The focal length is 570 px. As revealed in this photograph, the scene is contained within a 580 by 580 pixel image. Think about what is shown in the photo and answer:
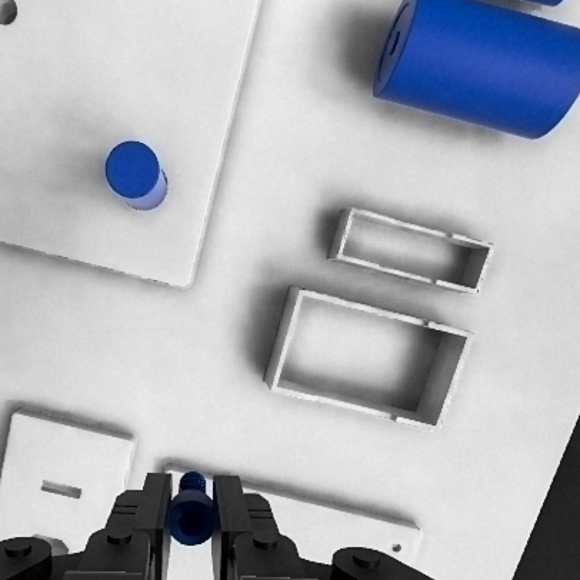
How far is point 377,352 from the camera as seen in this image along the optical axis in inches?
9.31

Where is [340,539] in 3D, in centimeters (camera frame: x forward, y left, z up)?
(22.9, -2.1, -10.4)

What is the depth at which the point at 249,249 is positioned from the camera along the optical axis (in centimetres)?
22.7

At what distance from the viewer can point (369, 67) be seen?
0.761 feet

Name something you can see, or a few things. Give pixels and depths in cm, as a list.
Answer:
- thick blue cylinder (533, 53): 20.6 cm
- small blue bolt (199, 513): 14.2 cm

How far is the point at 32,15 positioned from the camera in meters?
0.20

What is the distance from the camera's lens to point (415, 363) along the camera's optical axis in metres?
0.24

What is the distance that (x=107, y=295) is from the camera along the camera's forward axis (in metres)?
0.22

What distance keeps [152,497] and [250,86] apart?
6.22 inches

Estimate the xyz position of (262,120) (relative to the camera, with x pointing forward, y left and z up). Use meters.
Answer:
(0.226, 0.013, 0.060)

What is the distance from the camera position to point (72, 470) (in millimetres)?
210

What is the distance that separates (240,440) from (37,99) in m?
0.15

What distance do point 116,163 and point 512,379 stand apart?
17.5 centimetres

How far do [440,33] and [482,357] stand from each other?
4.61 inches

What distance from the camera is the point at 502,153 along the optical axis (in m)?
0.24
